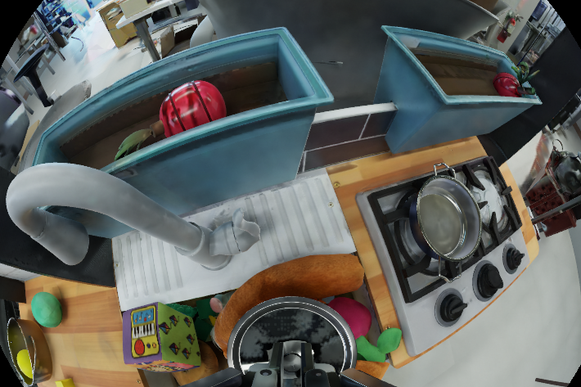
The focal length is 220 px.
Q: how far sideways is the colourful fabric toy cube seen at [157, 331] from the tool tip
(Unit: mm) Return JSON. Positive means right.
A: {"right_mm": -154}
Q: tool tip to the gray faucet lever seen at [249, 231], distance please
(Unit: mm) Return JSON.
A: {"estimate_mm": 108}
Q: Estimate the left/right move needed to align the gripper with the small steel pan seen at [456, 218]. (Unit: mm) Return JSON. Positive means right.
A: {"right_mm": 206}
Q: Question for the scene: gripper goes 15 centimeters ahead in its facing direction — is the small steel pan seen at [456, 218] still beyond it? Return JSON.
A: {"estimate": false}
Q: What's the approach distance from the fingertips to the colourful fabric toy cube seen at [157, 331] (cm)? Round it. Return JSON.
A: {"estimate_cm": 6}
